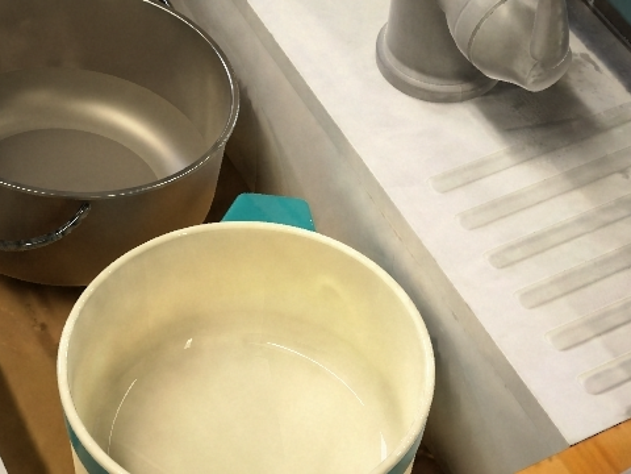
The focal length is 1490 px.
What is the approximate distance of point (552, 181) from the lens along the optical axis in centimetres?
51.1

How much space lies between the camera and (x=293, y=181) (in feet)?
1.959

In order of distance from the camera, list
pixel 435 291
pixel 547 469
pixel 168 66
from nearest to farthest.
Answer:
pixel 547 469, pixel 435 291, pixel 168 66

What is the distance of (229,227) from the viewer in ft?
1.751

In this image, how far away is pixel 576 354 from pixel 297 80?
152 mm

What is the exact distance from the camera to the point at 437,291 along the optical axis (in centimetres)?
50.1

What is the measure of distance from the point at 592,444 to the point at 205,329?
0.580 feet

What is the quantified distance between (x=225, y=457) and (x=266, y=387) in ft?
0.114

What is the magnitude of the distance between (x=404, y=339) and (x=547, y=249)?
0.063 metres

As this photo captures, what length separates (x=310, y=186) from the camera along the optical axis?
58.1 cm

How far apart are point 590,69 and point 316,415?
16.2cm

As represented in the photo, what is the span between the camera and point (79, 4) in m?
0.630

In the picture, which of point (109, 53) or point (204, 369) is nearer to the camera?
point (204, 369)

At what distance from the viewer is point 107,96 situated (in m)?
0.659

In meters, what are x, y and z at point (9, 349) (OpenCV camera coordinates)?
(-0.116, 0.043, 0.567)

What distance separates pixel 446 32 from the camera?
513 millimetres

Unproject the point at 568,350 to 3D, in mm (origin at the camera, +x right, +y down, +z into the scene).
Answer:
(79, 35, 465)

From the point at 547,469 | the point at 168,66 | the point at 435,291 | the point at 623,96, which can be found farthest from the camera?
the point at 168,66

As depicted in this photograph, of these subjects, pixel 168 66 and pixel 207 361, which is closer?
pixel 207 361

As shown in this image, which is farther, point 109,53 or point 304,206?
point 109,53

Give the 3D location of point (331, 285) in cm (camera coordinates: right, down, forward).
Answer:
(0.6, 1.7, 54.3)

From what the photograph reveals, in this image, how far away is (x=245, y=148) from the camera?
0.641 metres

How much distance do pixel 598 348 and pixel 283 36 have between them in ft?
0.566
